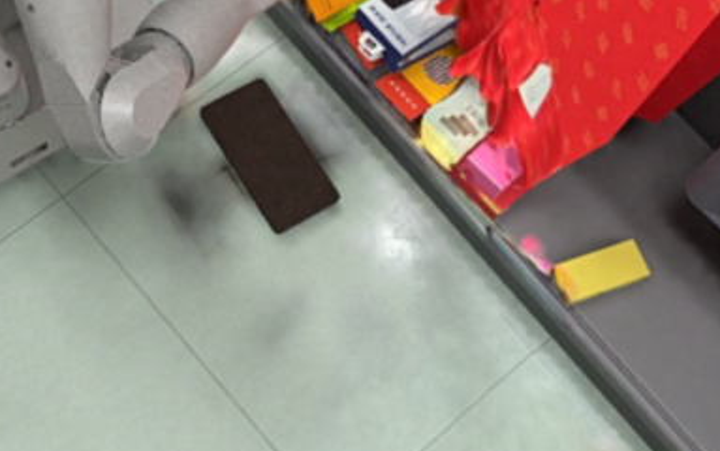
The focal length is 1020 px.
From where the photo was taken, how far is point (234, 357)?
6.056 ft

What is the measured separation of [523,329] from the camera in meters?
1.969

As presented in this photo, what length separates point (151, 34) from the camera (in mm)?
1209

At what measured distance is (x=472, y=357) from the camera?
193.2cm

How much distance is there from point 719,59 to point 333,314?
796mm

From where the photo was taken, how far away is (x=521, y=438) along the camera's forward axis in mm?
1898

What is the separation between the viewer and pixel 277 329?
1879mm

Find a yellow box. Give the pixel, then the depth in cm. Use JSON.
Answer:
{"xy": [566, 275], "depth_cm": 181.5}

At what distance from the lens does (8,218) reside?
1.851 m

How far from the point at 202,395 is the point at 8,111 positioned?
60.5 cm

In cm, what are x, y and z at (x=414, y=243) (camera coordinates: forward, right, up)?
(198.7, 10.3, -3.4)

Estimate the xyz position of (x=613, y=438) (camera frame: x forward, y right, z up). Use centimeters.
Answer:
(193.1, 46.1, -39.1)

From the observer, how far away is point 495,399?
1913mm

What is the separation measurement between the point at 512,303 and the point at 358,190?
36.5 cm
